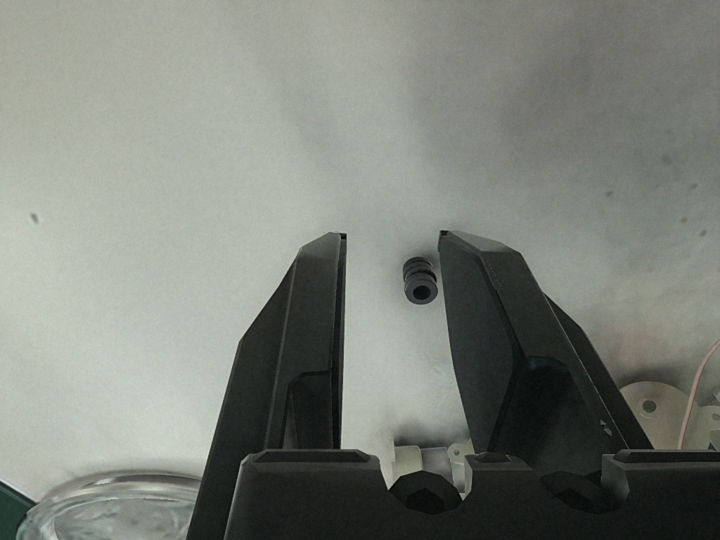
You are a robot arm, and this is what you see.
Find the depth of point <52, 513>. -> The camera is 20.3 centimeters from point <52, 513>.
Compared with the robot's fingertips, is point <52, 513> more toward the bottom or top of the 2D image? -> Point <52, 513> is nearer the bottom of the 2D image than the robot's fingertips.
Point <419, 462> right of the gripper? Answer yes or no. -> yes
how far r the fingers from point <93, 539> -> Approximately 24.9 centimeters.
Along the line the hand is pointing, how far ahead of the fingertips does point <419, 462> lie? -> Looks like 0.6 centimeters.
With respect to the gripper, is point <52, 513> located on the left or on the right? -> That's left.
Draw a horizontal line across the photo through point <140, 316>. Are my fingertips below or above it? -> The fingertips appear above point <140, 316> in the photo.
